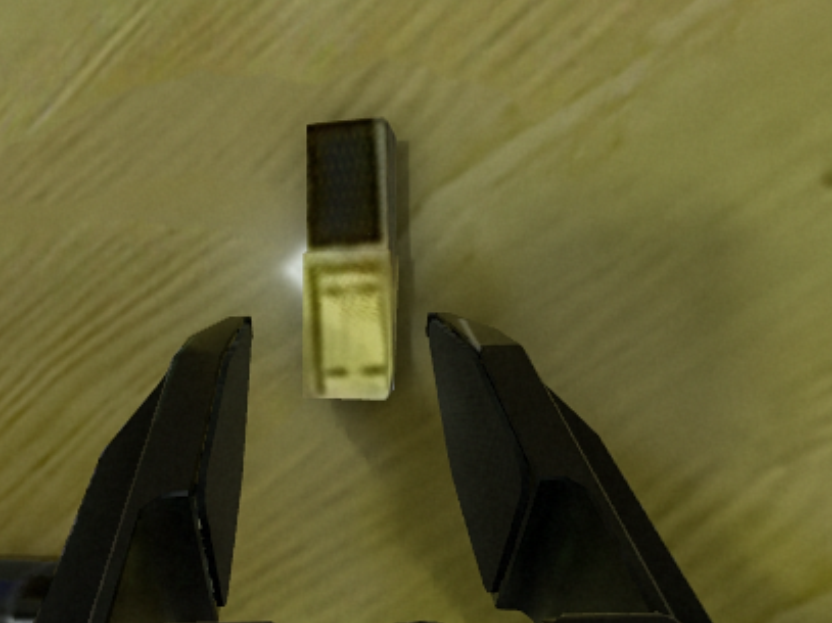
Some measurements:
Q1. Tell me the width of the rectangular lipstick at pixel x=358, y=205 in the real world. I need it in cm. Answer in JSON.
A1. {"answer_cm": 2.3}

